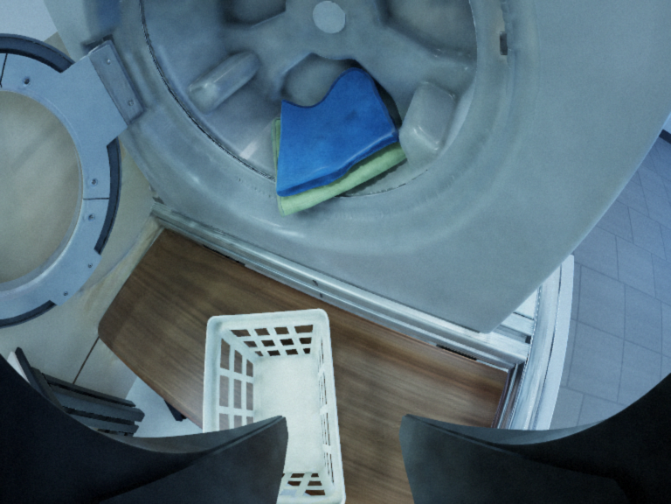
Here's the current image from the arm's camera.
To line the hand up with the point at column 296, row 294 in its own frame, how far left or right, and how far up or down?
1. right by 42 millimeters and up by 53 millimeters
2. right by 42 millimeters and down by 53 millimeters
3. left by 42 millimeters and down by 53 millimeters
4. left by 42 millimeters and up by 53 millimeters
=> 3
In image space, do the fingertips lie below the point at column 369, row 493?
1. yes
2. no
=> 2
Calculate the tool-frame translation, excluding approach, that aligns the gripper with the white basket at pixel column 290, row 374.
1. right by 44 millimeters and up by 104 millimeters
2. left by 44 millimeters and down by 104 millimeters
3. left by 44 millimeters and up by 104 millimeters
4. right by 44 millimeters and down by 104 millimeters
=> 2
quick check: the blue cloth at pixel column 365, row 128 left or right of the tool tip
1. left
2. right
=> 2
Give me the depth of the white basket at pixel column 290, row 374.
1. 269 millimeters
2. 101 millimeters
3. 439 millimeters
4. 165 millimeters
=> 1
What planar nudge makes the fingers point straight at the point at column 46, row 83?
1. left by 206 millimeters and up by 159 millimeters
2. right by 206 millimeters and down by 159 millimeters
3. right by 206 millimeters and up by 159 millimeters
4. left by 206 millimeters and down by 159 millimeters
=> 1
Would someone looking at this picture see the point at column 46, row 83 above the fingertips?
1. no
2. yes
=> 2
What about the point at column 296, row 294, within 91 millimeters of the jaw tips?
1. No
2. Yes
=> 1
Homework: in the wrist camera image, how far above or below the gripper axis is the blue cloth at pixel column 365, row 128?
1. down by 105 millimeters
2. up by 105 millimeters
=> 2
